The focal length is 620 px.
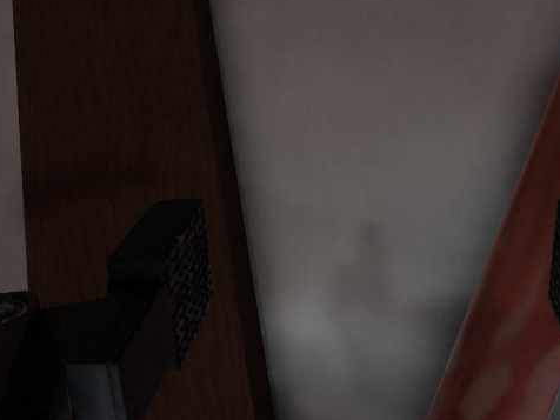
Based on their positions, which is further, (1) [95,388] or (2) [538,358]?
(2) [538,358]

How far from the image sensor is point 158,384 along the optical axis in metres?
0.088

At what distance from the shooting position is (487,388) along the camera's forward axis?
0.178m

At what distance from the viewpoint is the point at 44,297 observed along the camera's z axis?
0.877ft

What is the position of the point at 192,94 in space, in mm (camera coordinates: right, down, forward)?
(-33, -46, 248)

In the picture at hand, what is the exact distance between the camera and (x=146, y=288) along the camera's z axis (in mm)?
88

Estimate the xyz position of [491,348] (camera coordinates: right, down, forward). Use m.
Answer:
(0.061, 0.040, 0.179)

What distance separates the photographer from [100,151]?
263 millimetres

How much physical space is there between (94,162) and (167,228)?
0.587 ft

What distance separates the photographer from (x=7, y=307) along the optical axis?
3.17 inches

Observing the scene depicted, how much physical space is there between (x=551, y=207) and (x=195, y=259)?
0.116 meters

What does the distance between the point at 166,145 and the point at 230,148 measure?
0.078 feet

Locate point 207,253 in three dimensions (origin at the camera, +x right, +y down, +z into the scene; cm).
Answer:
(-1.1, 0.6, 10.7)

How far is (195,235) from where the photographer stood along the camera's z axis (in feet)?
0.329

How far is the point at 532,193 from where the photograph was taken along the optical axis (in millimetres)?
179

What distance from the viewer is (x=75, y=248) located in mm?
263

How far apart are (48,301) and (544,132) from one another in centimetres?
19.6

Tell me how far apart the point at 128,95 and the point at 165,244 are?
182 mm
